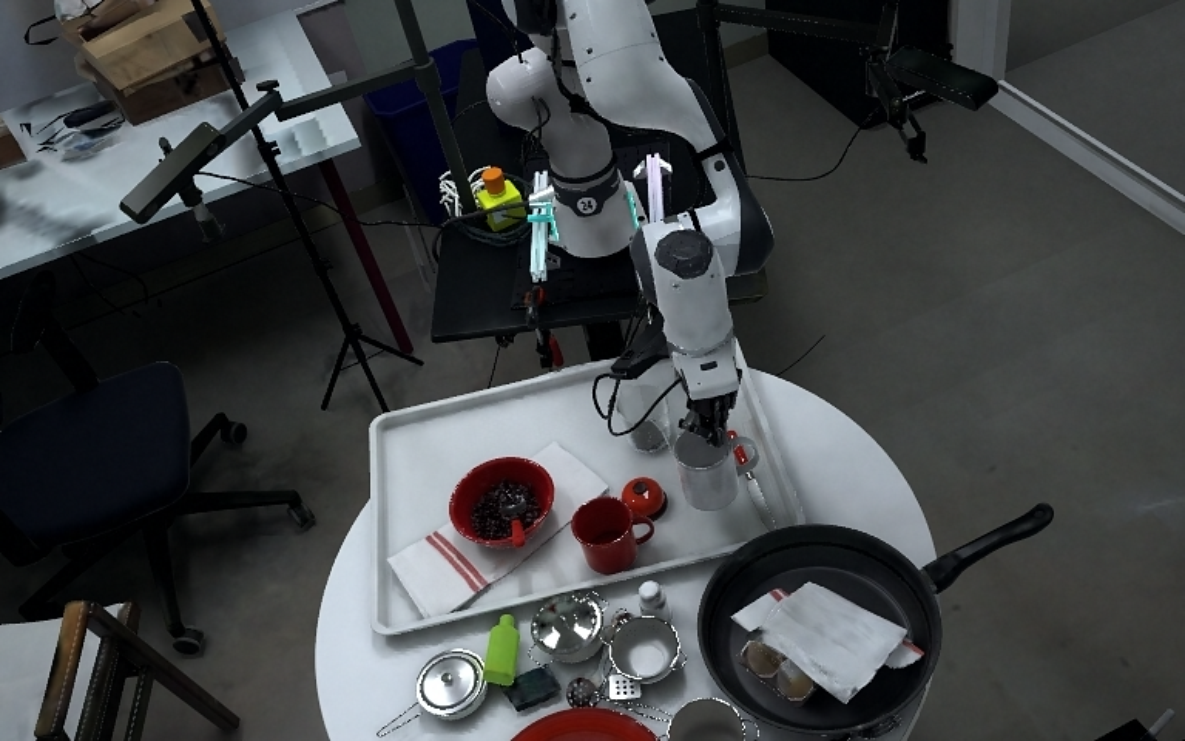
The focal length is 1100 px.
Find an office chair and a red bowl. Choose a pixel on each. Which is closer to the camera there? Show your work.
Office chair: at (53, 459), depth ≈ 251.8 cm
Red bowl: at (462, 519), depth ≈ 167.6 cm
Depths: 167.6 < 251.8
Answer: red bowl
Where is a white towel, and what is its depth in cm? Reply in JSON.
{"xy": [790, 629], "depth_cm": 136.5}
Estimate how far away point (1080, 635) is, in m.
2.177
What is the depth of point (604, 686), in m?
1.479
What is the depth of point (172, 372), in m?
2.670
